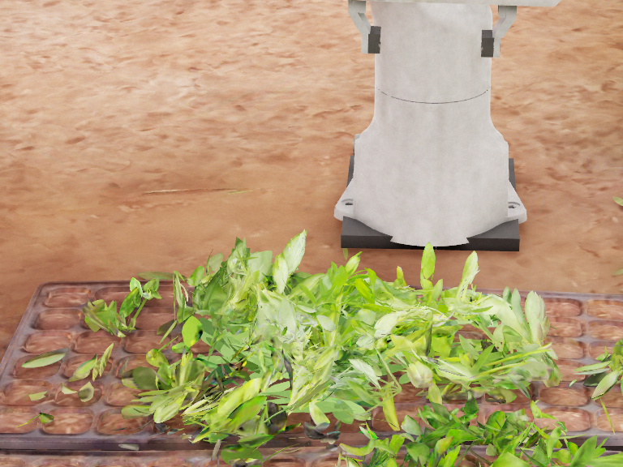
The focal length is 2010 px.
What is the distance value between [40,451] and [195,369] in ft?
0.466

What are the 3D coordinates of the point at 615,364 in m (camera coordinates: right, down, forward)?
(0.241, 0.104, 1.597)

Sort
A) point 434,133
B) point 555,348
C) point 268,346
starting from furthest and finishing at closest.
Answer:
1. point 434,133
2. point 555,348
3. point 268,346

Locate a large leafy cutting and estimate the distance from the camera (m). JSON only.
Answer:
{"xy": [268, 319], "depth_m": 1.522}

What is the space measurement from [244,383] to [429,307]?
15.8cm

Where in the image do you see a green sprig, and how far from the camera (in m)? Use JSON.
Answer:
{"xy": [81, 372], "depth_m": 1.619}

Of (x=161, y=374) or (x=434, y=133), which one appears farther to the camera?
(x=434, y=133)

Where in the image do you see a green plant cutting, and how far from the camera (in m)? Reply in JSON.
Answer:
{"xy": [92, 316], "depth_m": 1.689}

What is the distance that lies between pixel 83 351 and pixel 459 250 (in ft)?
1.394

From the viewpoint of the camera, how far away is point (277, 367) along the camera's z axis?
151.2 cm

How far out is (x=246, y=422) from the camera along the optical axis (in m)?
1.505

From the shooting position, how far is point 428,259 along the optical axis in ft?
5.282

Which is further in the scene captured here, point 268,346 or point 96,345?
point 96,345

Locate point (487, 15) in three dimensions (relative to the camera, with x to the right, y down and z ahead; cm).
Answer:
(16.4, -20.2, 186.9)

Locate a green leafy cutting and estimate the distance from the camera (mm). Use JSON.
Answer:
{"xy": [366, 369], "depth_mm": 1517}

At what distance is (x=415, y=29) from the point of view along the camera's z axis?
184.1 cm

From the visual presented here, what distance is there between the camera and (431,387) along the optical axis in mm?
1552

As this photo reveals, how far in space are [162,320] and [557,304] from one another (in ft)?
1.114

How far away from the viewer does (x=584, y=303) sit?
1727mm

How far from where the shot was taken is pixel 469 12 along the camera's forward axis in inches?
72.72

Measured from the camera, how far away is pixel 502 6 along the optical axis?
1.533m
